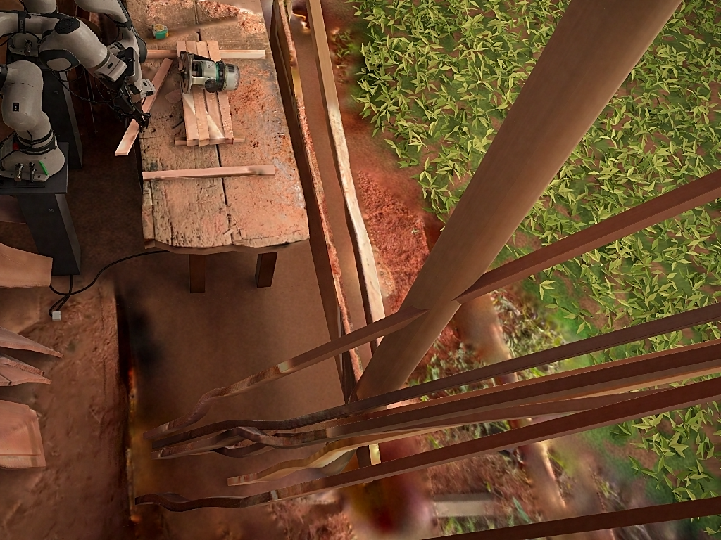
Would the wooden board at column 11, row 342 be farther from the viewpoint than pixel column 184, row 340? No.
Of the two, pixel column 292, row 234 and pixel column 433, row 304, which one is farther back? Pixel column 292, row 234.
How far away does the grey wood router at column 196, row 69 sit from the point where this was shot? Approx. 268 centimetres.
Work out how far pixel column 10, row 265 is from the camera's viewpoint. Approx. 268 centimetres.
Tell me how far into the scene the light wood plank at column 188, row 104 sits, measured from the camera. Approx. 266 centimetres.
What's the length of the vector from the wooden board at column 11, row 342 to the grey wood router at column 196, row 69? Approx. 125 centimetres.
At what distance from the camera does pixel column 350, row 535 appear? Approx. 271 centimetres.
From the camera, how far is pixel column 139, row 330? Approx. 294 centimetres.
